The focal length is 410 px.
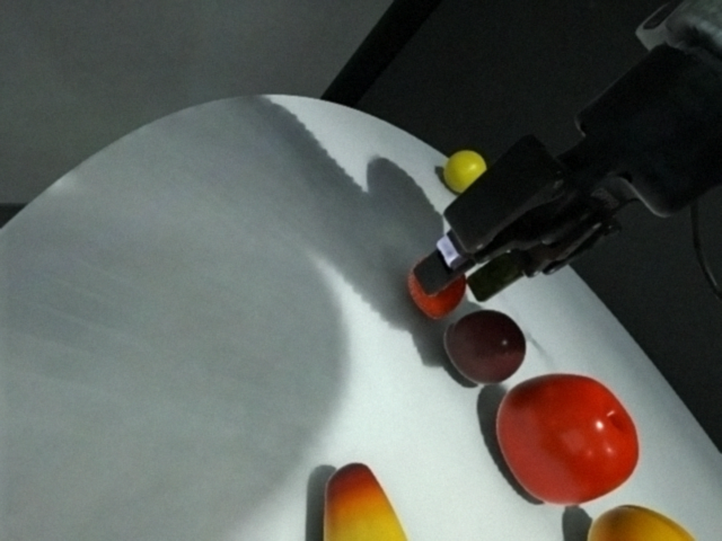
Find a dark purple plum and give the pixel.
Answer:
(489, 334)

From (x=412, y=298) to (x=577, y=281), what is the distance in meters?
0.56

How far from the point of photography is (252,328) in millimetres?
188

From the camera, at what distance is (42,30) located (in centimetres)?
65.6

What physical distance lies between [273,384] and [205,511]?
55 millimetres

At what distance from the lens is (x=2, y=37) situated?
2.086 feet

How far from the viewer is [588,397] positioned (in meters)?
0.24

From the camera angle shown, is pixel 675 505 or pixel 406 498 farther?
pixel 675 505

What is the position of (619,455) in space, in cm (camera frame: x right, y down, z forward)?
(14.1, 10.1, 22.4)

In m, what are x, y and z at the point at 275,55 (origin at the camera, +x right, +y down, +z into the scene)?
(-0.193, -0.488, 0.937)

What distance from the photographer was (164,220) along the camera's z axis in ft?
0.63

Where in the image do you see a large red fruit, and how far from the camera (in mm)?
(597,451), 223 mm

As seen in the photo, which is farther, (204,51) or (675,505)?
(204,51)

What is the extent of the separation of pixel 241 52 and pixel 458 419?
2.946ft

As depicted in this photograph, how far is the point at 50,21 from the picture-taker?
2.136 feet

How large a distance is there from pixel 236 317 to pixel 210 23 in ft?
2.67

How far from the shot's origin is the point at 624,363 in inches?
24.43

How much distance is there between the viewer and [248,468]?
150 millimetres
